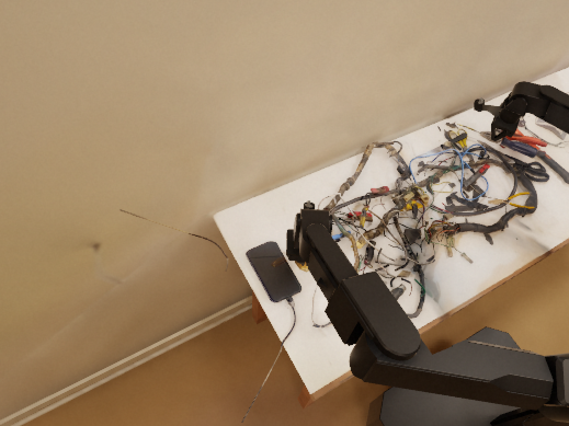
**Give the depth of the wiring harness branch at <395, 153> relative to the camera.
[1] 8.4 ft
[2] 2.4 ft
[3] 4.5 ft**
[3] 4.5 ft

**dist the spot at pixel <528, 337> to the black handled scissors at <521, 164>?
[1] 1.6 ft
[2] 3.1 ft**
[2] 3.1 ft

**What's the camera depth reading for the black handled scissors at <521, 164>?
[1] 4.7 ft
[2] 2.2 ft**
[1] 4.7 ft

**I'm checking: the black smartphone at <285, 279> further than 6.5 ft from the camera?
[1] Yes
[2] No**
[2] No

**Camera distance of the spot at pixel <504, 334>?
[1] 5.7 ft
[2] 3.7 ft**
[1] 5.7 ft

**Is the spot at pixel <484, 366> further away from the camera than the spot at pixel <462, 314>?
[1] No
[2] Yes**
[1] No

**Please tell me whether the spot at pixel <528, 337> or the spot at pixel <534, 384> is farther from the camera.
[1] the spot at pixel <528, 337>
[2] the spot at pixel <534, 384>**
[1] the spot at pixel <528, 337>

